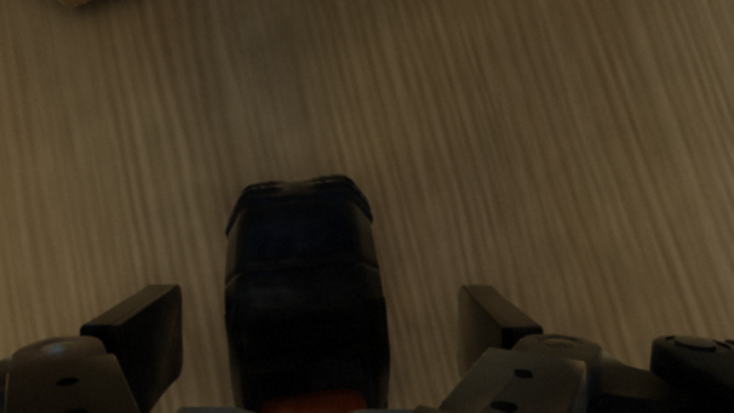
In the gripper's camera frame, the direction toward the spot at pixel (586, 59) is up.
As shown by the wrist cam, the gripper reaches the spot at pixel (82, 132) in aim by moving up.
The side offset from the fingertips to the spot at pixel (586, 59) works out to 3.5 inches right.
To line up with the spot at pixel (709, 305), the gripper must shift right.
To center on the spot at pixel (82, 132), the arm must translate left.
